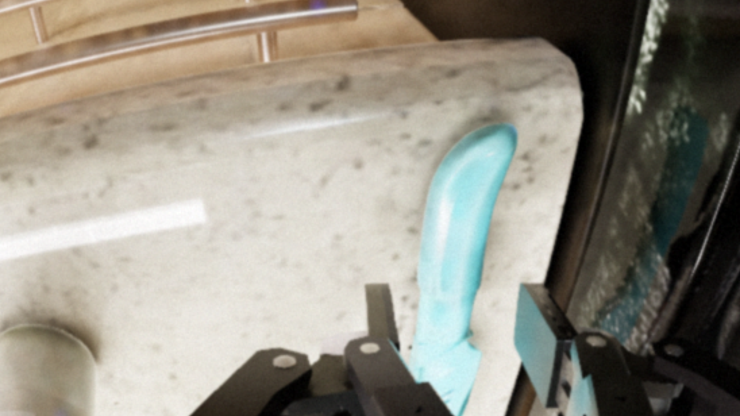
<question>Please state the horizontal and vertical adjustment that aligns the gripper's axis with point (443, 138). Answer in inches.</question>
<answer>left 0.1 in and up 2.0 in</answer>
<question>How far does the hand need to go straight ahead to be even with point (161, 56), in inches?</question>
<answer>about 4.9 in</answer>
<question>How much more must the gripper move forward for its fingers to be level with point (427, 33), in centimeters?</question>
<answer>about 13.4 cm</answer>
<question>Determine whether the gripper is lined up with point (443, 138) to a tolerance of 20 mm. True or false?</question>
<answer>false</answer>
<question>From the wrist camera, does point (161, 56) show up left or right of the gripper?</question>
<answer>left</answer>
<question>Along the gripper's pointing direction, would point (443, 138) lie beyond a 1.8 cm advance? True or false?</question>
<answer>false</answer>
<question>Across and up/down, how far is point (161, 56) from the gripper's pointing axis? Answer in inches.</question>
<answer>left 5.0 in and up 3.1 in</answer>
